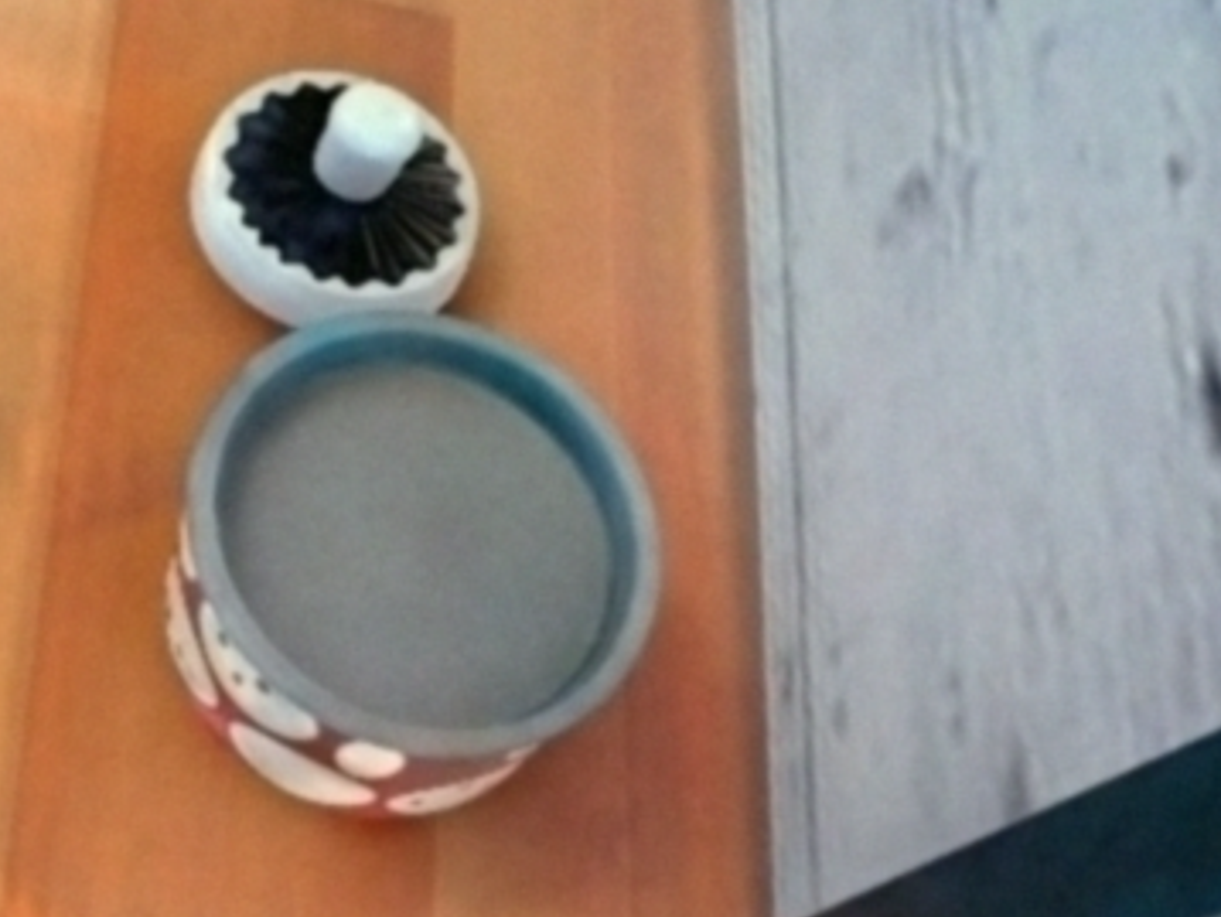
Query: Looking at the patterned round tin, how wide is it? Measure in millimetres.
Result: Something like 70 mm.
